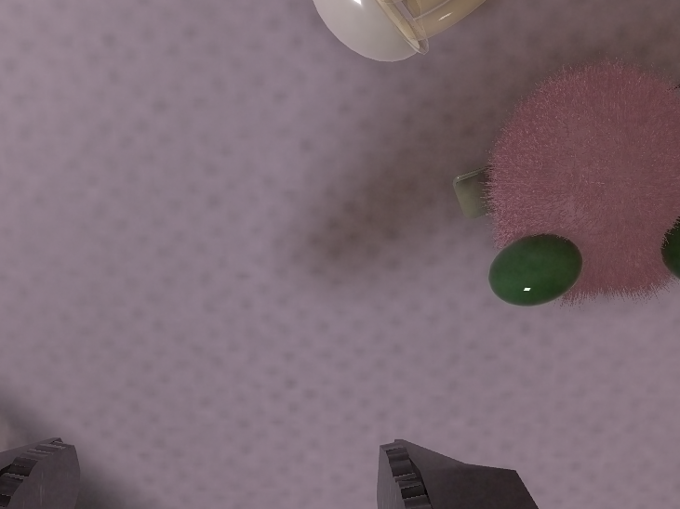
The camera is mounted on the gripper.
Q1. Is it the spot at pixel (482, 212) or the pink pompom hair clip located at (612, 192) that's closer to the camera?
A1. pink pompom hair clip located at (612, 192)

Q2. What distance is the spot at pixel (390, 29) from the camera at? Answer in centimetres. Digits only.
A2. 15.7

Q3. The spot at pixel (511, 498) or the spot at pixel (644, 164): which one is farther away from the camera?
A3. spot at pixel (644, 164)

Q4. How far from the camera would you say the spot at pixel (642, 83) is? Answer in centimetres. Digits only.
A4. 17.2

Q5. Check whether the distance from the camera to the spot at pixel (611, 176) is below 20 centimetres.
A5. Yes.

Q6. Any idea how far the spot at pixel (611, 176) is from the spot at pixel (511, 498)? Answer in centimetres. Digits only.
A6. 6.6

